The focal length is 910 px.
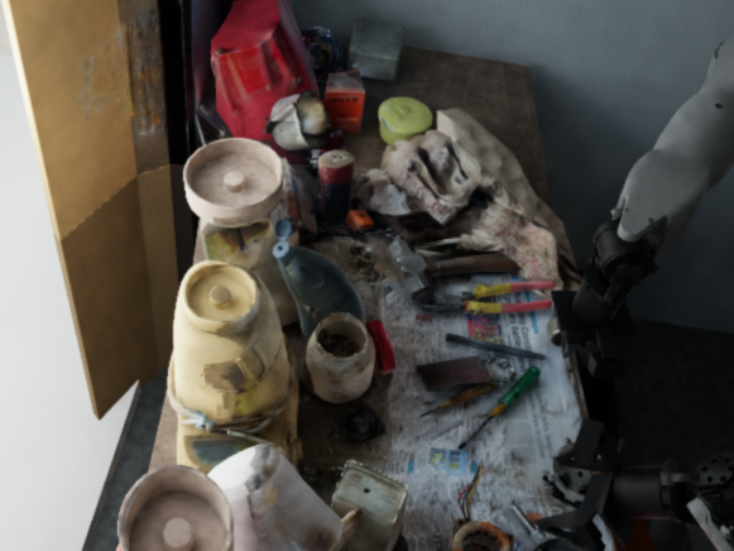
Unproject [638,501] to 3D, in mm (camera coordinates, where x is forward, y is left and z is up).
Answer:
(977, -293, -243)

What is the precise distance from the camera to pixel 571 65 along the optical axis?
1.863 m

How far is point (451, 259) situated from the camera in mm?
1418

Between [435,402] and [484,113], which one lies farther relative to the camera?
[484,113]

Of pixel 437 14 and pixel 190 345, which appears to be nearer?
pixel 190 345

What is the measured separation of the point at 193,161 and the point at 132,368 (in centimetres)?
94.2

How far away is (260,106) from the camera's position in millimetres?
1555

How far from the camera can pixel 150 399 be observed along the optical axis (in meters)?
2.081

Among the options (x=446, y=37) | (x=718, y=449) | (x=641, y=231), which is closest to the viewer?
(x=641, y=231)

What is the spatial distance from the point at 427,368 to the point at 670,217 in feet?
1.290

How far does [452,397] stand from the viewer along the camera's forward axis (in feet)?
4.161

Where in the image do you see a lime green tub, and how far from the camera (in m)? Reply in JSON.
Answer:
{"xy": [412, 119], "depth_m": 1.599}

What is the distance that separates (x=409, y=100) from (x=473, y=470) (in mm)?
714

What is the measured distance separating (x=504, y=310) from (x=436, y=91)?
0.543m

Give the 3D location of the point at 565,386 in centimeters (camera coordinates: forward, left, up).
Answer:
(131.9, -28.7, -16.0)

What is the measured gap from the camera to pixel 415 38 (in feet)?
6.100

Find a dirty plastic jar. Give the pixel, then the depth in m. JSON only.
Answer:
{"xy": [327, 370], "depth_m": 1.197}

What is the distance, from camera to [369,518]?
1.047 metres

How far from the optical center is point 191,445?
108.7 centimetres
